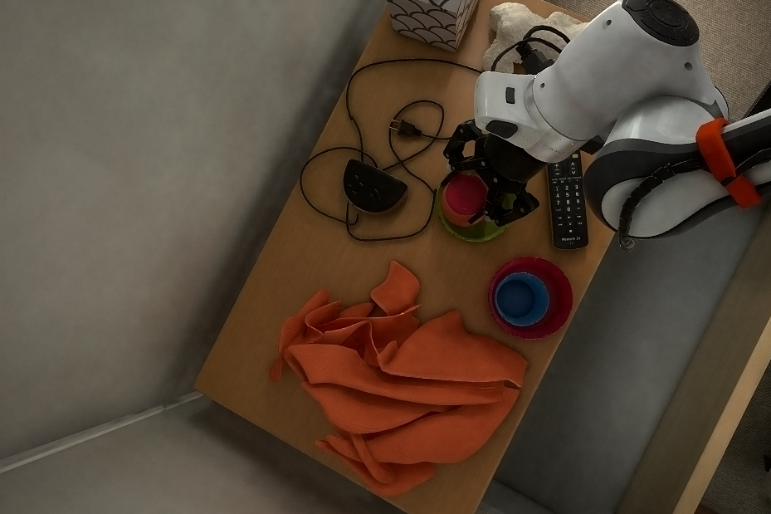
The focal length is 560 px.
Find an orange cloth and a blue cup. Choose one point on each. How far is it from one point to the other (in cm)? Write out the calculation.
Orange cloth: pixel (356, 390), depth ≈ 74.7 cm
Blue cup: pixel (523, 309), depth ≈ 84.4 cm
Offset in the image plane ≈ 26.6 cm
Depth offset = 84.4 - 74.7 = 9.7 cm
Total distance = √(offset in the image plane² + depth offset²) = √(26.6² + 9.7²) = 28.3 cm
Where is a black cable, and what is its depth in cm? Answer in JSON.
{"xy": [408, 127], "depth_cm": 87.6}
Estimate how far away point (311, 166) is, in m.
0.908
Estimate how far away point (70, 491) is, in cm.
64.3
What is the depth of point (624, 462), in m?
1.034
